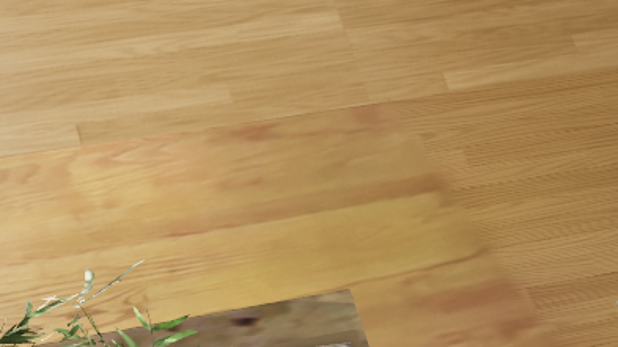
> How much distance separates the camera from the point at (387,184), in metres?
3.66 meters
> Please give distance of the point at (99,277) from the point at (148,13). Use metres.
0.76 meters
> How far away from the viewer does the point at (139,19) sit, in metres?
3.85 meters
